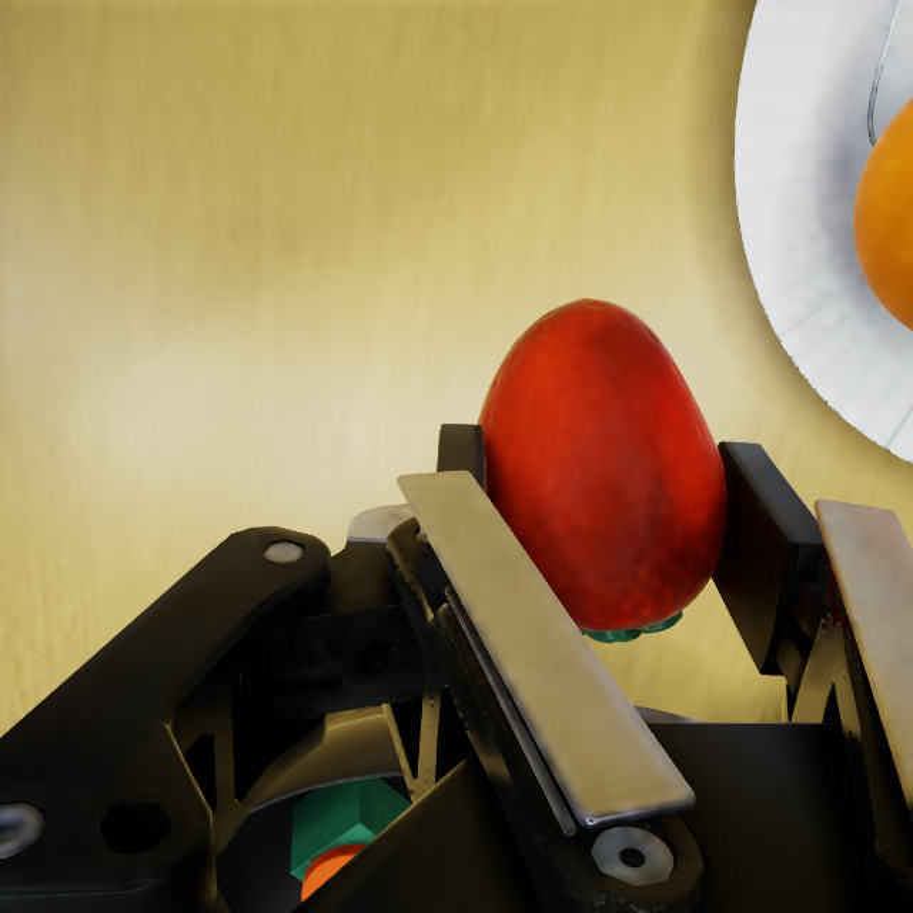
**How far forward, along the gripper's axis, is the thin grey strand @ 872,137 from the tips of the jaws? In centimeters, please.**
Around 11.6 cm to go.

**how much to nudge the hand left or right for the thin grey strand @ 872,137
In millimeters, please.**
86 mm right to line up with the thin grey strand @ 872,137.

